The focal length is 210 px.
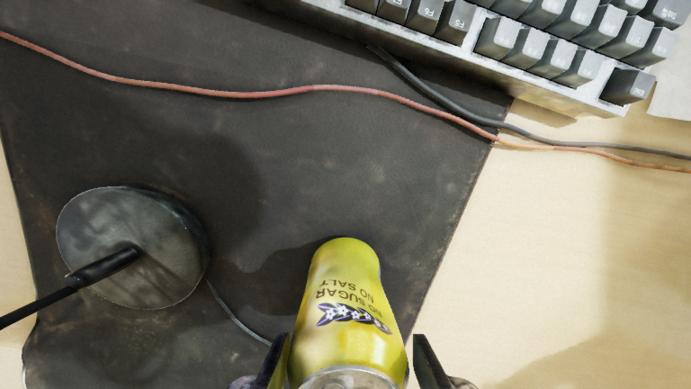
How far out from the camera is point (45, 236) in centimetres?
20.2

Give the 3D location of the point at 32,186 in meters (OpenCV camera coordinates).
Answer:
(-0.281, -0.007, 0.188)

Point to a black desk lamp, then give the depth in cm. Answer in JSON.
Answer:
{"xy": [139, 228], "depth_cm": 17.6}

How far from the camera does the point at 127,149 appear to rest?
177 mm

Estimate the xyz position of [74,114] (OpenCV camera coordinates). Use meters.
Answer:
(-0.220, -0.065, 0.169)

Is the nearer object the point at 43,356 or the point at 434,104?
the point at 434,104

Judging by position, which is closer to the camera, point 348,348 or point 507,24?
point 348,348

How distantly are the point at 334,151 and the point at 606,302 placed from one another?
33.7cm

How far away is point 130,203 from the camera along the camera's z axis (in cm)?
17.0

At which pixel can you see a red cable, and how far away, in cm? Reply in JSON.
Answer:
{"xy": [479, 131], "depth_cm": 16.4}

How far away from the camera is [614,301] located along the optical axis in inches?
8.97

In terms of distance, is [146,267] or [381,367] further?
[146,267]

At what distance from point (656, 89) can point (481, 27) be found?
0.160 m

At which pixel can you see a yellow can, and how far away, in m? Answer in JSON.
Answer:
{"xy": [354, 316], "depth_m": 0.109}

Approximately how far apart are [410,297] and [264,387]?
0.173 meters

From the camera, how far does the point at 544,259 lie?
213 mm

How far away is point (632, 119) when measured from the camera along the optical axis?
17.3cm

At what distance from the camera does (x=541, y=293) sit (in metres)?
0.225

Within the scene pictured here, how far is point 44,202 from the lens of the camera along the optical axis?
7.55 inches

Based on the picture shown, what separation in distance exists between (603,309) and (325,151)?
1.142 ft
